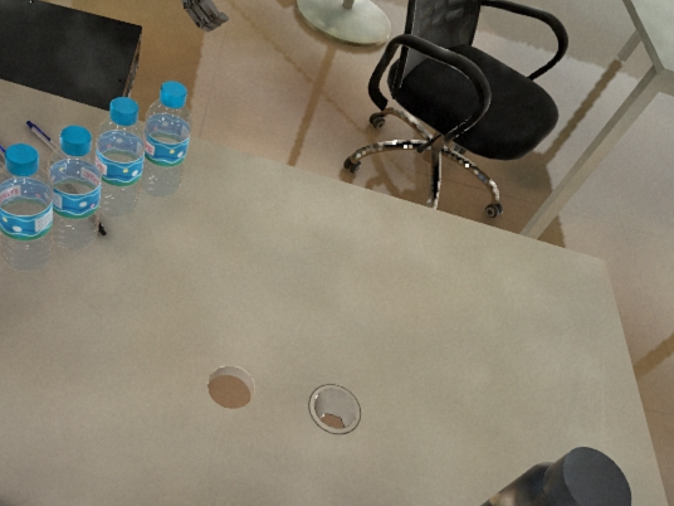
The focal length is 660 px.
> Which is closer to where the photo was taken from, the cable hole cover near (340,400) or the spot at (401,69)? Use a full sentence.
Of the cable hole cover near (340,400) and the spot at (401,69), the one in front from the camera's view is the cable hole cover near (340,400).
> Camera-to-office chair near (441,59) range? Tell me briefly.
The office chair near (441,59) sits 176 cm from the camera.
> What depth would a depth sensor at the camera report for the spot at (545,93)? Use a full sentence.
The distance between the lens and the spot at (545,93) is 214 cm.
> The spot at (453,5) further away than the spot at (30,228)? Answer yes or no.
yes
